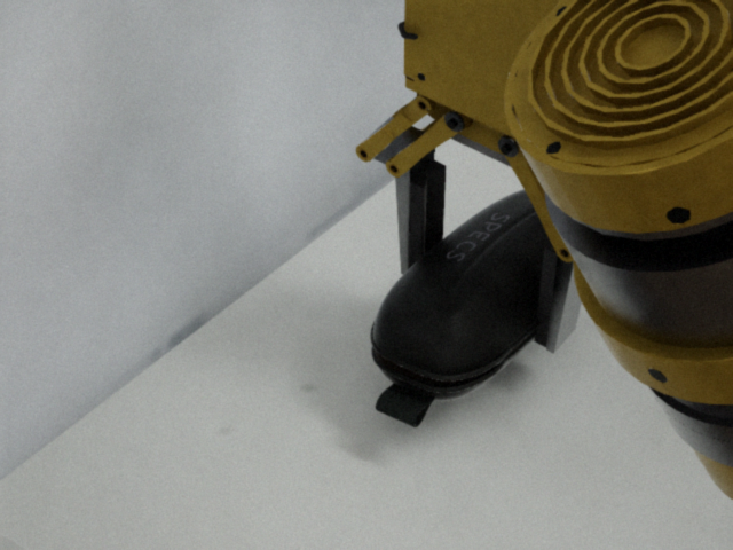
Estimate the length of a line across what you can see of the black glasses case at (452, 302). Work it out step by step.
Actual size: about 7.1 cm
Edges: (418, 260), (504, 366)
Apparent size = sqrt((504 - 418)^2 + (366 - 260)^2) = 136 px
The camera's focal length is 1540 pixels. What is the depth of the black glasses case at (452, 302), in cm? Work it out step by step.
Distance from the camera = focal length * actual size / apparent size = 1540 * 7.1 / 136 = 80.4 cm
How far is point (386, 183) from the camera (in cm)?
95.3
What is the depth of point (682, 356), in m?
0.362
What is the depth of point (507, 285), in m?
0.748
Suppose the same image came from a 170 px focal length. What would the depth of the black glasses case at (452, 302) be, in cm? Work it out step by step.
Distance from the camera = focal length * actual size / apparent size = 170 * 7.1 / 136 = 8.9 cm
